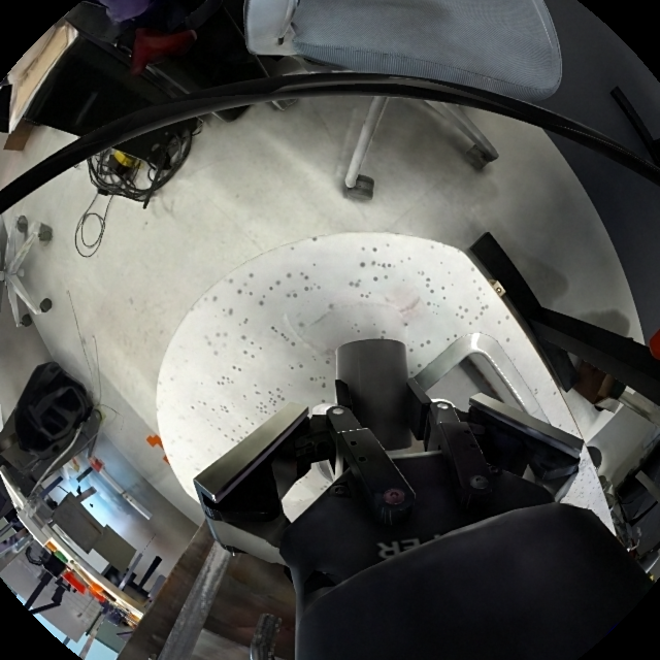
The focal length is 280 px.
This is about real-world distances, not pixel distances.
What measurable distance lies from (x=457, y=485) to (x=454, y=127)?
861 millimetres

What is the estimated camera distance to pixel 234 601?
200mm

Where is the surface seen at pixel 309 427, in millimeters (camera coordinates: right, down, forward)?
(-8, 40, 112)

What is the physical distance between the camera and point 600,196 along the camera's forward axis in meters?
0.55

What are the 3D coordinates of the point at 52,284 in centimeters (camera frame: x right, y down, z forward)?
(-136.8, -22.6, 90.7)

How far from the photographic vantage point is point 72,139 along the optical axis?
71.2 cm

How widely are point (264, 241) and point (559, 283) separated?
88.8cm

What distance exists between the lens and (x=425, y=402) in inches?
5.03

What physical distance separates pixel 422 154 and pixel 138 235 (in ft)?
3.05

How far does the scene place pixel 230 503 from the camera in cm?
6.5

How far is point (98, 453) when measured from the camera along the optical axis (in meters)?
1.15

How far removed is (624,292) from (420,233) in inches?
32.47

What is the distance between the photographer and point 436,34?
20.9cm

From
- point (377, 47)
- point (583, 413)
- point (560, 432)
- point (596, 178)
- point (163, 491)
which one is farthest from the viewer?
point (163, 491)

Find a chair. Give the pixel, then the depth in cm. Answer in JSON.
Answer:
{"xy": [15, 289], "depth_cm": 77.3}

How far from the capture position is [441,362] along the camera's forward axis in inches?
7.75

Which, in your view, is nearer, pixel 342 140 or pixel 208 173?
pixel 342 140

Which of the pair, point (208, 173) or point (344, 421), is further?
point (208, 173)
